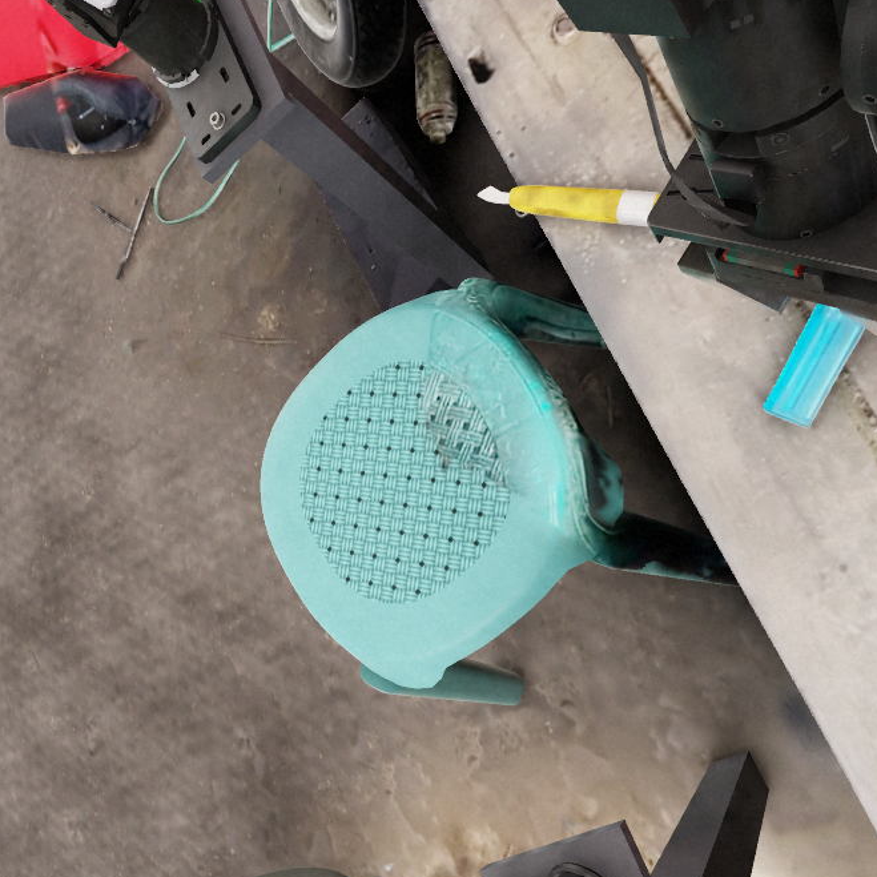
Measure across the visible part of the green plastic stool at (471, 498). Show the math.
Actual span ≈ 30.9 cm
Edges: (298, 594), (588, 434)
Span in pixels = √((588 - 298)² + (594 - 434)²) = 331 px
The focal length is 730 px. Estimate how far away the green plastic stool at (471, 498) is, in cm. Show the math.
Distance = focal length × actual span / span in pixels = 730 × 30.9 / 331 = 68.1 cm
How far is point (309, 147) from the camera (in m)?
0.72
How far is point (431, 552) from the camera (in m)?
0.64
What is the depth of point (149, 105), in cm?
153.8
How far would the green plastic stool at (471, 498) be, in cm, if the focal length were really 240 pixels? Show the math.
Distance = focal length × actual span / span in pixels = 240 × 30.9 / 331 = 22.4 cm
